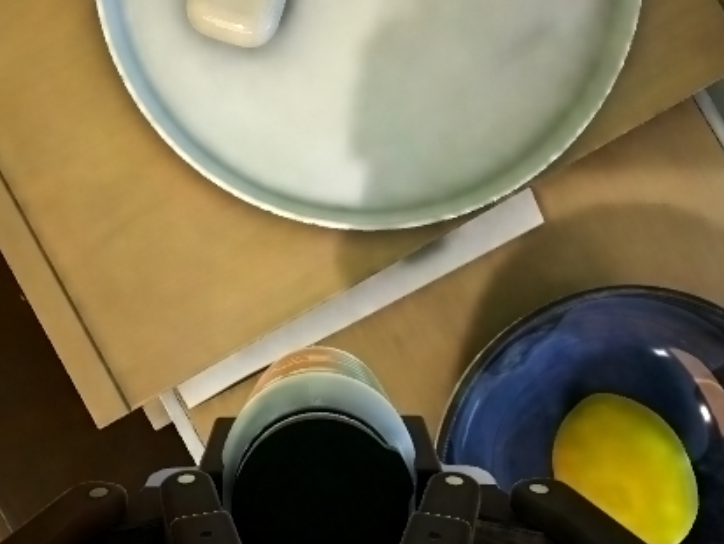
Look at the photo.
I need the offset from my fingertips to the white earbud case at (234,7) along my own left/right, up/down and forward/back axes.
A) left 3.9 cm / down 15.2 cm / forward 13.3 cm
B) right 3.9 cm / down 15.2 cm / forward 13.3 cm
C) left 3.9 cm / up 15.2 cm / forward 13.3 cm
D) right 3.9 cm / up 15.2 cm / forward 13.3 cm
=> C
